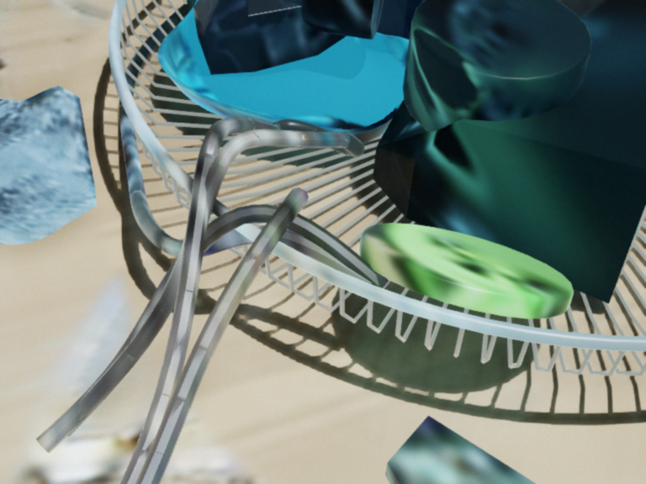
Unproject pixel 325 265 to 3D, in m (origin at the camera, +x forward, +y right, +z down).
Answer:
(0.292, 0.001, 0.007)

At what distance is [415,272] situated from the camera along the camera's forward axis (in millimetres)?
287

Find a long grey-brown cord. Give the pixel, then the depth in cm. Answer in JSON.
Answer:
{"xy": [143, 466], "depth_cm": 25.0}

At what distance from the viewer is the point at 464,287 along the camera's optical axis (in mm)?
282

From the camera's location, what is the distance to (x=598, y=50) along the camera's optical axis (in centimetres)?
35.3

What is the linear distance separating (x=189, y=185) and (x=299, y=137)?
0.038m

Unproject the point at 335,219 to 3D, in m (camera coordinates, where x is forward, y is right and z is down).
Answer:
(0.363, 0.004, -0.008)

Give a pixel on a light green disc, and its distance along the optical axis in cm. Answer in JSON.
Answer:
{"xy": [495, 273], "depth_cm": 30.3}

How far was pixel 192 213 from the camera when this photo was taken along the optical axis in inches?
11.45

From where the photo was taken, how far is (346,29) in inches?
15.70

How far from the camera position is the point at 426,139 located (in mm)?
339

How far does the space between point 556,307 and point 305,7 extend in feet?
0.551

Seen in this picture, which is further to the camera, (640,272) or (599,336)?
(640,272)

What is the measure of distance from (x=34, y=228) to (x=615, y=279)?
193mm

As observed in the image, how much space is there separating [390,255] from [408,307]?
0.018 meters

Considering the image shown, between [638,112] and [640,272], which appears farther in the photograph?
[640,272]

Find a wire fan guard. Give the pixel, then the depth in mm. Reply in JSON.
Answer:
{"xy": [469, 324], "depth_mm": 281}

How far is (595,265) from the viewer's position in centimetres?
32.8

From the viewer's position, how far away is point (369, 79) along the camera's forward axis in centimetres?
41.6
